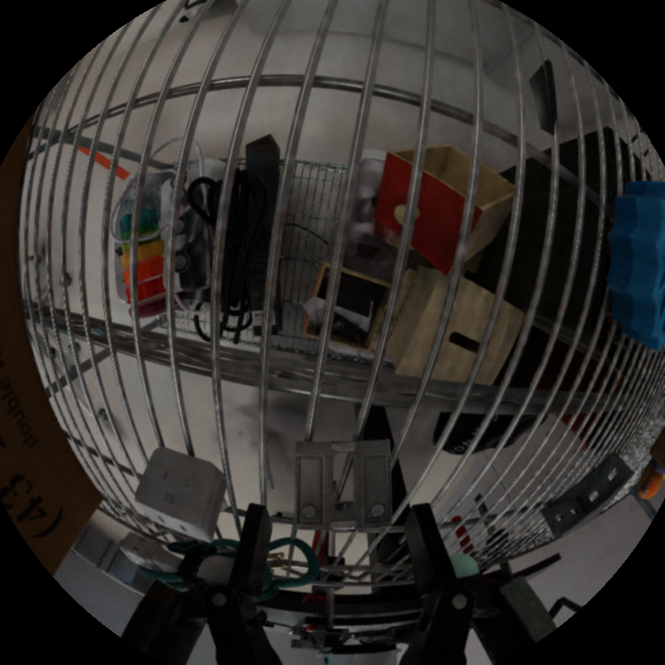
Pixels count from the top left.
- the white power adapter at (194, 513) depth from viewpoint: 3 inches
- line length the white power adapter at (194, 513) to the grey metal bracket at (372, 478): 3 inches
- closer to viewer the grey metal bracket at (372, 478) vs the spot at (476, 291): The grey metal bracket at (372, 478)
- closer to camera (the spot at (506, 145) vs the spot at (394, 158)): The spot at (394, 158)
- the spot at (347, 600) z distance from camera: 9 inches
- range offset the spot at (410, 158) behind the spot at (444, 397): 5 inches
